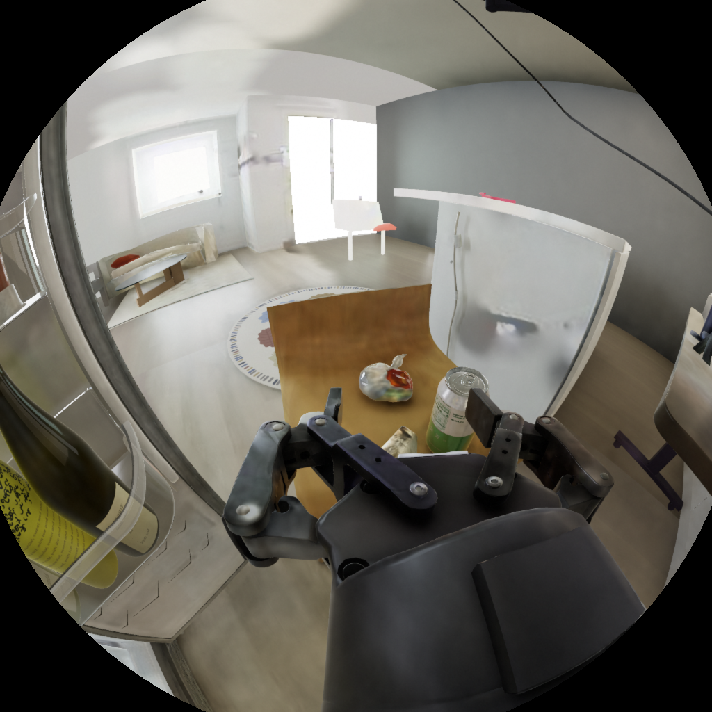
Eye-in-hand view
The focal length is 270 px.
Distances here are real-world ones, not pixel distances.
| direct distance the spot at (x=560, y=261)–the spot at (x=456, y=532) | 0.783m |
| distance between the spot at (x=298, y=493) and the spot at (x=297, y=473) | 0.031m |
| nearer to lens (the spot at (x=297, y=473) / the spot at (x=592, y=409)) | the spot at (x=297, y=473) |
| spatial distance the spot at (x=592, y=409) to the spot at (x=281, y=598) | 1.745m |
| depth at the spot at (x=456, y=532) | 0.039m |
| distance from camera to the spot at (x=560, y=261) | 0.537m |
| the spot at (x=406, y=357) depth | 0.551m |
